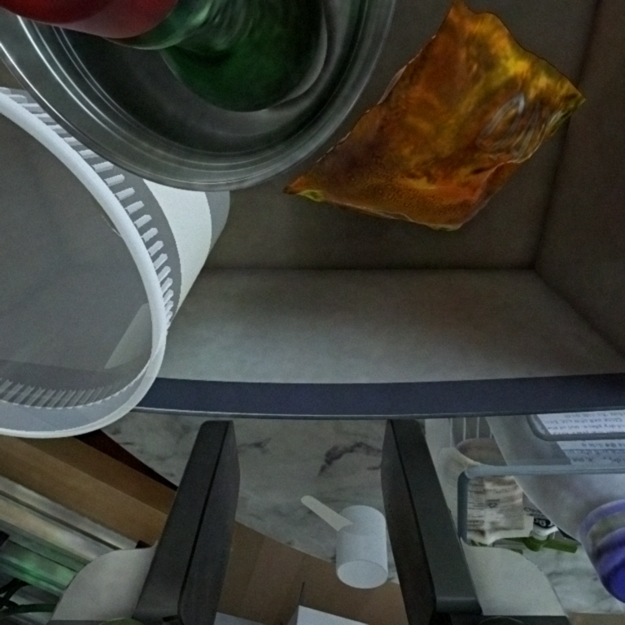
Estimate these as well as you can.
**Question:** Looking at this photo, what's the depth of the small translucent scoop at column 360, row 539?
**Answer:** From where the picture was taken, the small translucent scoop at column 360, row 539 is about 12.7 inches away.

**Question:** What depth would a depth sensor at the camera report for point column 464, row 98?
**Answer:** Point column 464, row 98 is at a depth of 4.1 inches.

**Question:** Find the distance between the orange packet at column 458, row 80 and the camera.
**Answer:** From the look of it, the orange packet at column 458, row 80 is 3.9 inches from the camera.

